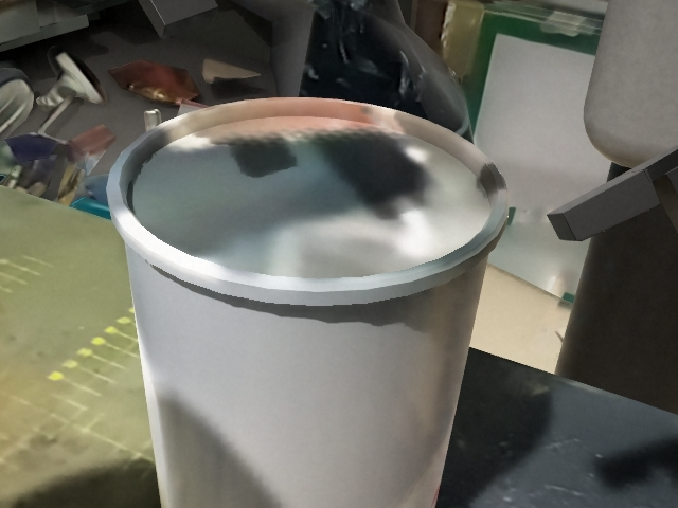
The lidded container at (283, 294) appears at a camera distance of 17.3 cm.
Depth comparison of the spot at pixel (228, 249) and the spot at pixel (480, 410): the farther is the spot at pixel (480, 410).
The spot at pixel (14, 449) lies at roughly 31.0 cm from the camera.
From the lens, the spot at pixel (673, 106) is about 46.8 cm away.
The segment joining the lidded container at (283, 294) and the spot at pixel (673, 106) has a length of 38.7 cm.
